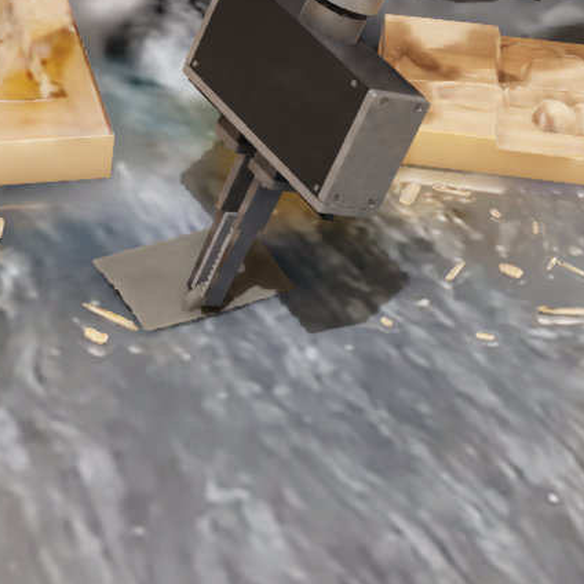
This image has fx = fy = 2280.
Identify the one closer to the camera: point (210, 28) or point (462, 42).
Point (210, 28), by the look of it.

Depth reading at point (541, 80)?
The camera is 1.57 m from point (541, 80).

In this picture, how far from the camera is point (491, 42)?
The camera is 1.59 m from point (491, 42).

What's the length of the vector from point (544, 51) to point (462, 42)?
approx 0.06 m

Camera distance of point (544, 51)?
Somewhere near 1.61 m.

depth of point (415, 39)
Close to 1.58 m.

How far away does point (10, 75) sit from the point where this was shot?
1.49 m or so.

